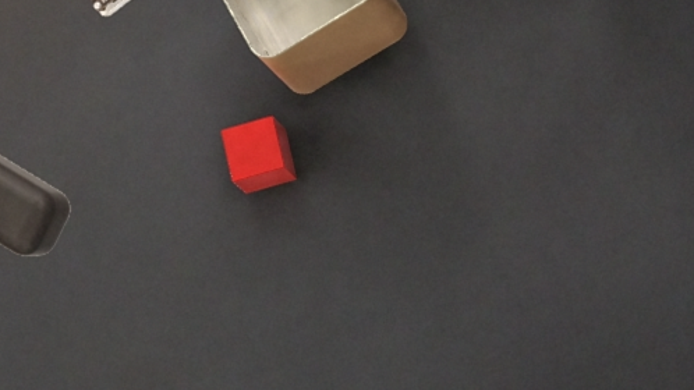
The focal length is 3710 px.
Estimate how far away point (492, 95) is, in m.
2.012
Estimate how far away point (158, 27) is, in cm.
207.4
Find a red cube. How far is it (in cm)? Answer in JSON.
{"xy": [255, 153], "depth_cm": 200.8}
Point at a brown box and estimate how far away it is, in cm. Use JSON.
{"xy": [361, 41], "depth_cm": 197.8}
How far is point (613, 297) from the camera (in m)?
1.965
